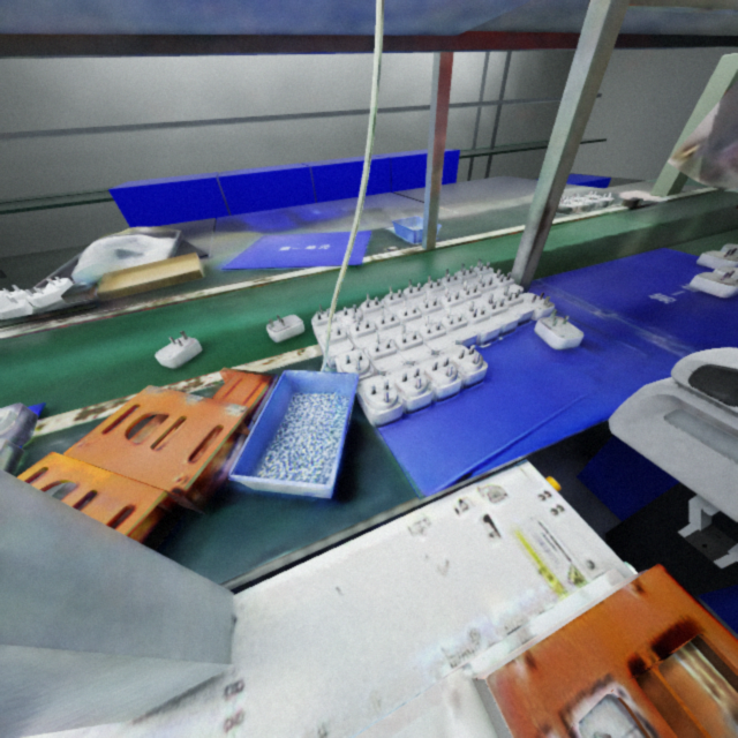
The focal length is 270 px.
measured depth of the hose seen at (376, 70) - 21.8 cm
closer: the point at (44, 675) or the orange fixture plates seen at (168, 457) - The point at (44, 675)
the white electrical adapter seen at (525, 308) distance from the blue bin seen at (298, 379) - 50.6 cm
